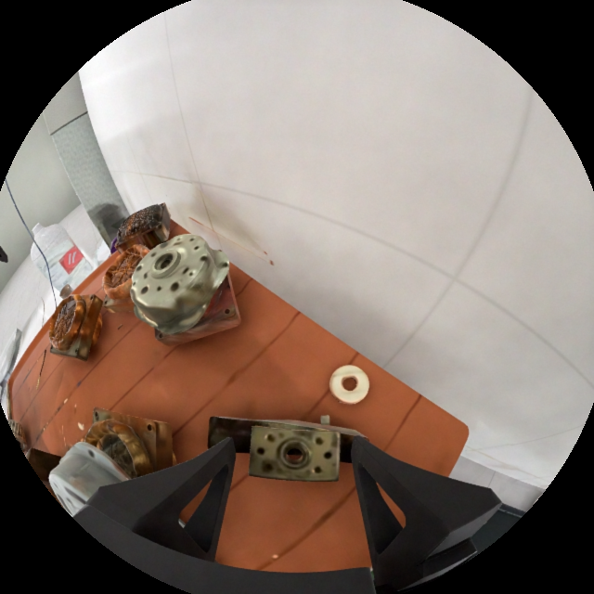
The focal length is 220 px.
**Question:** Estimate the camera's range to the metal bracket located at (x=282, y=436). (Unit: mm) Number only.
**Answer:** 95

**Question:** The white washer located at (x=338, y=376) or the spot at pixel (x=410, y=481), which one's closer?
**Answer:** spot at pixel (x=410, y=481)

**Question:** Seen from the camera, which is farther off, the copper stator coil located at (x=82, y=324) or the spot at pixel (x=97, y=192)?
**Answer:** spot at pixel (x=97, y=192)

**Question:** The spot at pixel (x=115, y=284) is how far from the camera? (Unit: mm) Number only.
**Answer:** 167

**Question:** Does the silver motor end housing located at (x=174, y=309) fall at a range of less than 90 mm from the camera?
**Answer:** No.

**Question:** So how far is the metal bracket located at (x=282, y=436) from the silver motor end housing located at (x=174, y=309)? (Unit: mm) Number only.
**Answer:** 108

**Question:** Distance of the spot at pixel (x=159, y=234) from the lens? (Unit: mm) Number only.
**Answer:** 238

